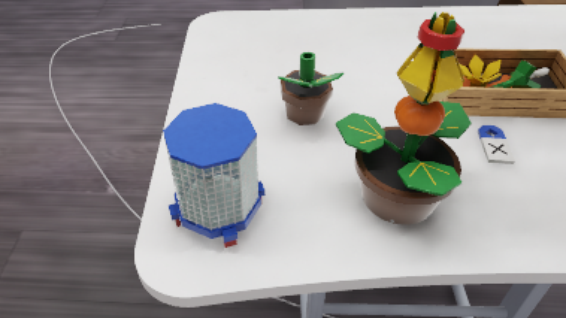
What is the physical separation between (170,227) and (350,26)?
0.402 meters

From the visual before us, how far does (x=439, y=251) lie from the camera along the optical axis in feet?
1.353

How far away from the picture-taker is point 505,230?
1.408ft

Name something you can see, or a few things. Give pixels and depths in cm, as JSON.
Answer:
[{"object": "small potted plant", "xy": [300, 96], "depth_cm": 49.0}, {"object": "pumpkin plant", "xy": [429, 173], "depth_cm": 37.4}, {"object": "tag", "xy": [496, 150], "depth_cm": 49.2}, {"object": "ring", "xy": [441, 42], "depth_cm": 32.0}]

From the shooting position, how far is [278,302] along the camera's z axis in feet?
3.604

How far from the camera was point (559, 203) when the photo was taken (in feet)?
1.482

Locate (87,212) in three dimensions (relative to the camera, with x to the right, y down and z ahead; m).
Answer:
(-0.532, 0.145, 1.260)

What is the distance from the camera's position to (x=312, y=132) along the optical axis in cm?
51.3

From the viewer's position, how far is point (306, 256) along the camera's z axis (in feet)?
1.329

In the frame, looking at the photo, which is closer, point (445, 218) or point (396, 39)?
point (445, 218)

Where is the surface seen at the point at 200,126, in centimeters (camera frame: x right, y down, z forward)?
(-6.5, -2.6, 37.0)

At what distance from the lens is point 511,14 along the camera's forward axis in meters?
0.695

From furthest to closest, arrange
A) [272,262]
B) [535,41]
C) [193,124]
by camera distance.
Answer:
[535,41]
[272,262]
[193,124]

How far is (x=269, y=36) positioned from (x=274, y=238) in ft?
1.093

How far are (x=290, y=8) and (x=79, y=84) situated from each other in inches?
37.71

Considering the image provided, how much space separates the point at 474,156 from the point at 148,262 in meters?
0.328

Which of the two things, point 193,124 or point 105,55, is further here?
point 105,55

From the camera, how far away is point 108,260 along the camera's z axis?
1159 millimetres
